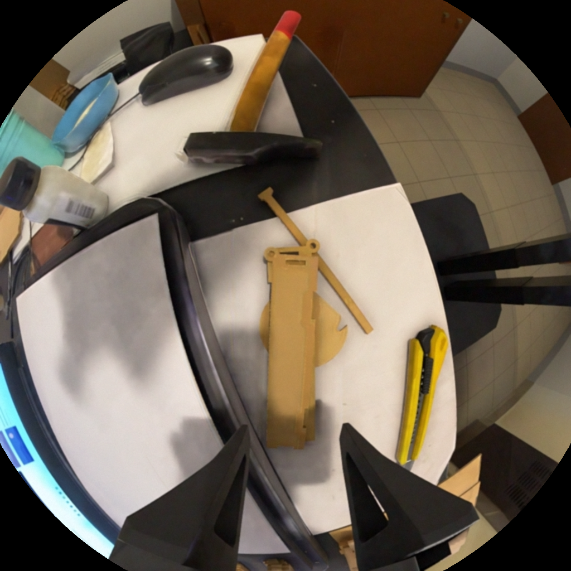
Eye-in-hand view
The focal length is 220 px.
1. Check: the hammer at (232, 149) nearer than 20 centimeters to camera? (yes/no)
Yes.
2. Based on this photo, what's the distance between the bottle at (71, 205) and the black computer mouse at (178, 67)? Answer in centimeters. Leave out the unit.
15.3
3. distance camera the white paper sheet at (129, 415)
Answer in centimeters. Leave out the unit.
10.5
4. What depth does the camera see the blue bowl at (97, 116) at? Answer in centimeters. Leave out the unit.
12.7
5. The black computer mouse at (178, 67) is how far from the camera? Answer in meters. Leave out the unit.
0.118
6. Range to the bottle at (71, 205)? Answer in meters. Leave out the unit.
0.101
